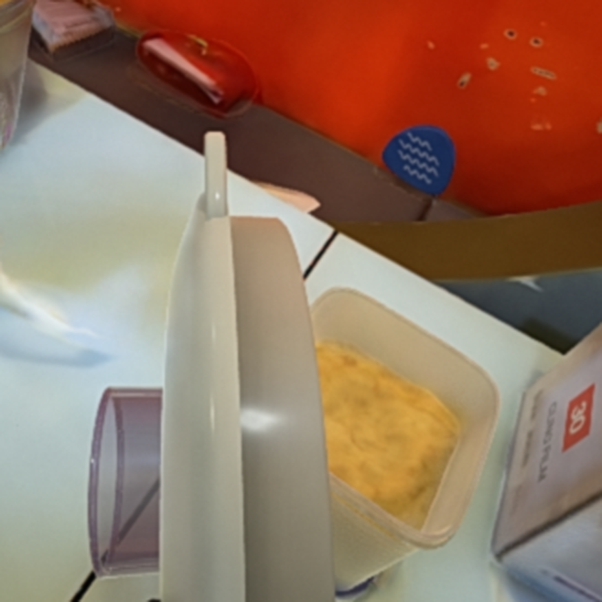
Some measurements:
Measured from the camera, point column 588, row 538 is 34.4 cm away.
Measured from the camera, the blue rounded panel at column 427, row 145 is 134.9 cm away.
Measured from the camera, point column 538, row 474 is 39.0 cm away.
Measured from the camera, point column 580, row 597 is 38.5 cm away.
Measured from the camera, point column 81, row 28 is 140.9 cm away.
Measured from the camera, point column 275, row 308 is 10.4 cm away.
